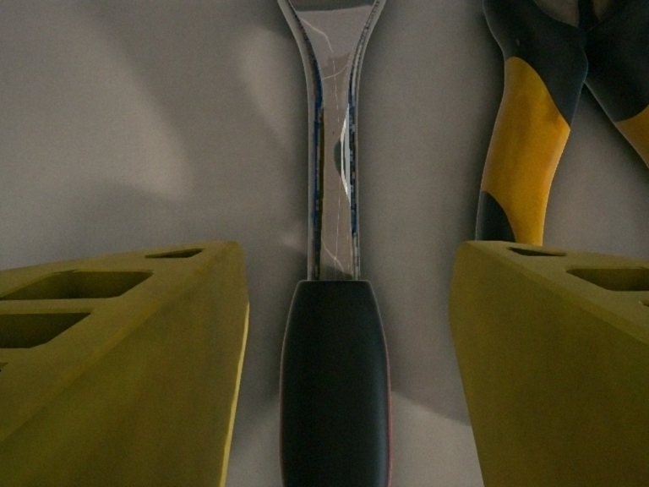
estimated depth of the spot at pixel (63, 49) = 11 cm.
the spot at pixel (292, 15) camera depth = 9 cm.
the spot at pixel (226, 92) camera range = 11 cm.
dist the spot at pixel (461, 410) to the spot at pixel (231, 142) = 8 cm.
nearer the camera, the spot at pixel (461, 410) or the spot at pixel (286, 2) = The spot at pixel (286, 2).
